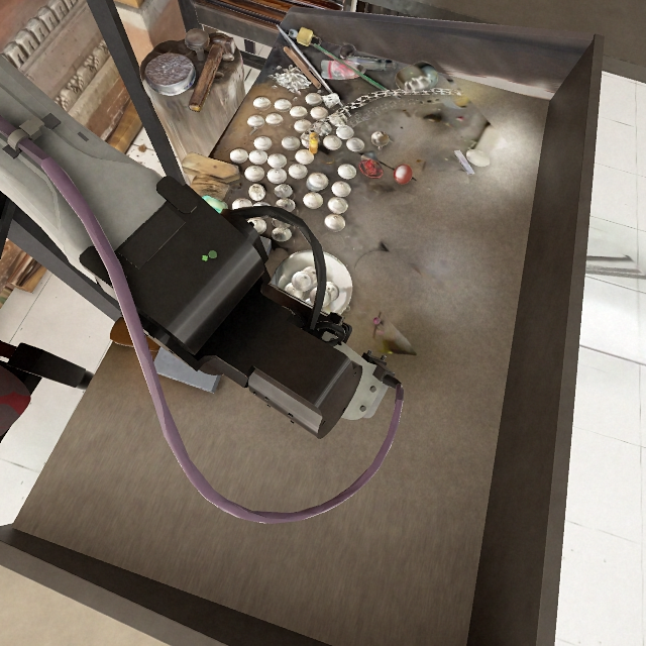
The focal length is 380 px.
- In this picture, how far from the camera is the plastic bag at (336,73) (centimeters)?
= 64.3
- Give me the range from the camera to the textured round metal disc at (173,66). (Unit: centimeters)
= 83.8
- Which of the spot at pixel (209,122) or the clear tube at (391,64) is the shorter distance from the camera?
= clear tube at (391,64)
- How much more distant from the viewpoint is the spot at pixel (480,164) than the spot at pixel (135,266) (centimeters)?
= 41.0
